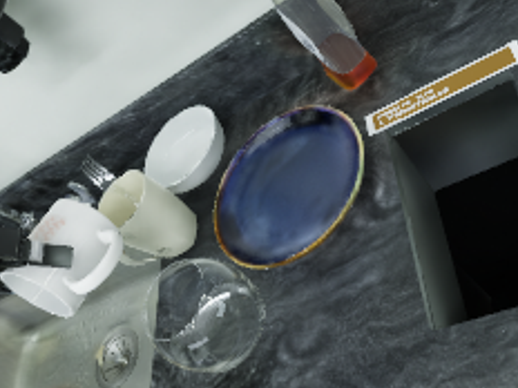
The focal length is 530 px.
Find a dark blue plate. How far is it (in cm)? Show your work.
Position in the image: (262, 201)
Endpoints: (225, 251), (354, 122)
Size in pixels = sqrt((354 - 225)^2 + (251 - 122)^2) = 182 px
Real size: about 22.0 cm
Distance from the camera = focal length * real size / size in pixels = 530 * 22.0 / 182 = 64.1 cm
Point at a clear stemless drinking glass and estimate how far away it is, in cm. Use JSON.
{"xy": [208, 299], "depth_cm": 52.7}
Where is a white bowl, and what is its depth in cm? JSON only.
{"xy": [184, 148], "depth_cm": 82.1}
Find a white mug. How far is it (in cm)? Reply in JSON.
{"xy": [61, 288], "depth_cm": 51.1}
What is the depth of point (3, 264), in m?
0.488
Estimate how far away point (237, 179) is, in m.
0.713
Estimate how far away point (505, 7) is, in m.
0.595
